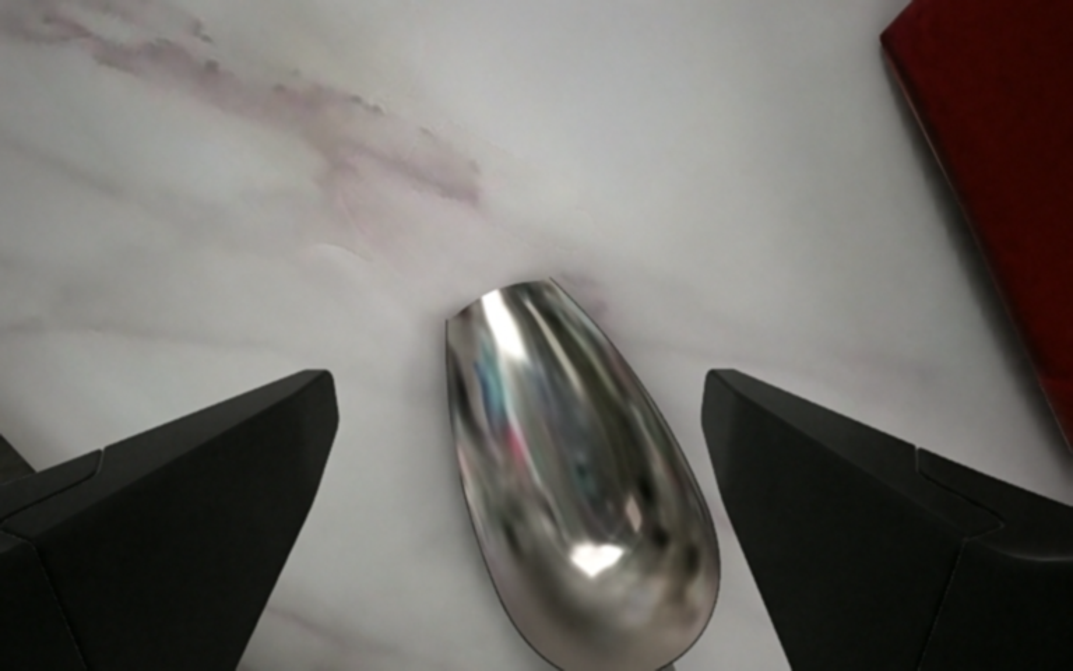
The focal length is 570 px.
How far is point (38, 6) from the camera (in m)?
0.28
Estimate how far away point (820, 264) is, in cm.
32.3
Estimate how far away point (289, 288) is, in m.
0.29
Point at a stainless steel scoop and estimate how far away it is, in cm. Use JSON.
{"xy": [572, 491], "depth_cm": 29.0}
